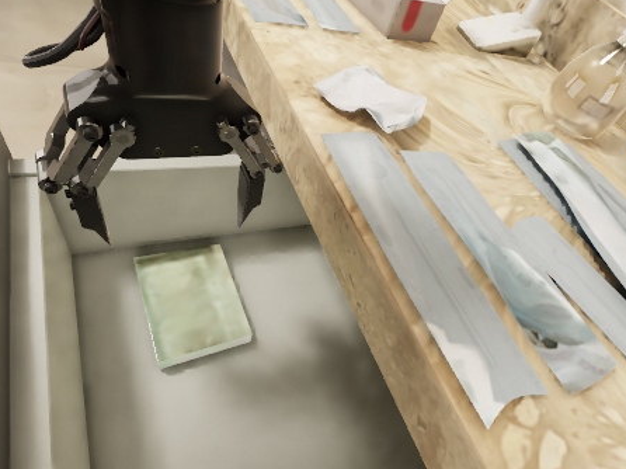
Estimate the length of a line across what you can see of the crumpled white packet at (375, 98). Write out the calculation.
True size ≈ 9.0 cm
Endpoints: (330, 75), (419, 120)
Apparent size = √((419 - 330)² + (120 - 75)²) = 100 px
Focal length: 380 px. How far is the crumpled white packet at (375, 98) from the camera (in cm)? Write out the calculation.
Distance = focal length · true size / apparent size = 380 · 9.0 / 100 = 34.2 cm
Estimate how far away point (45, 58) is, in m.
0.170
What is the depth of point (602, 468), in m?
0.199
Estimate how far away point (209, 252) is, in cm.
39.4
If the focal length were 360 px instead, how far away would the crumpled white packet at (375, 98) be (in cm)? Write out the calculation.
Distance = focal length · true size / apparent size = 360 · 9.0 / 100 = 32.4 cm
